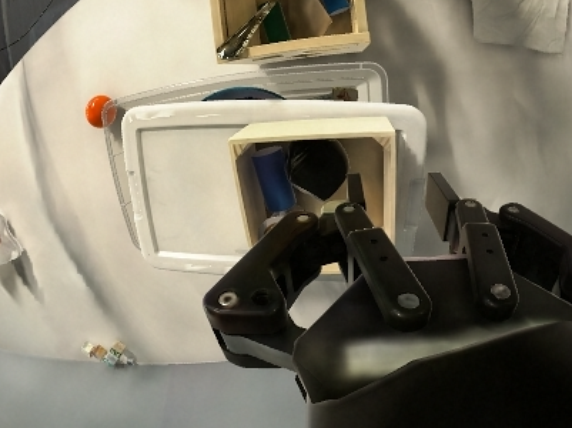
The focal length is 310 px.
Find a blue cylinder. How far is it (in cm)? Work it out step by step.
Location: (271, 169)
Edges: (265, 148), (282, 211)
Span in the image = sqrt((282 - 265)^2 + (211 - 148)^2) = 65 px
Actual span ≈ 6.0 cm
Depth = focal length * actual span / span in the image = 310 * 6.0 / 65 = 28.6 cm
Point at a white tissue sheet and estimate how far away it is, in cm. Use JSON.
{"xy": [519, 17], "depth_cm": 35.1}
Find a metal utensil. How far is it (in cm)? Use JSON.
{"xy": [230, 52], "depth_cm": 24.4}
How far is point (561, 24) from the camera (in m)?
0.347
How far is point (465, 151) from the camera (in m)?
0.422
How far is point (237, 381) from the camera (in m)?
0.508
